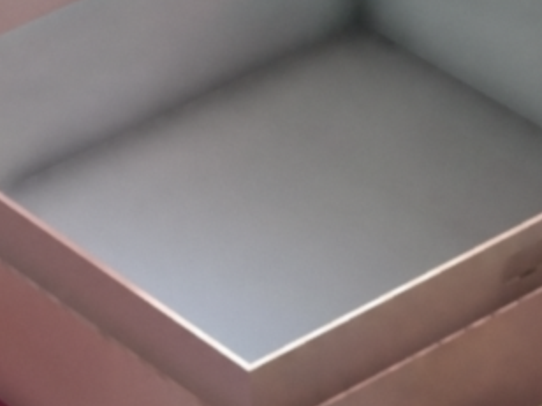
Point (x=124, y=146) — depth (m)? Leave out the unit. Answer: 1.117
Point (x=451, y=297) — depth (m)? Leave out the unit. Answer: 0.949
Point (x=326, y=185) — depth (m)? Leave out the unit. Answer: 1.094
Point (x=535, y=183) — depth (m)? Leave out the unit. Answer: 1.088
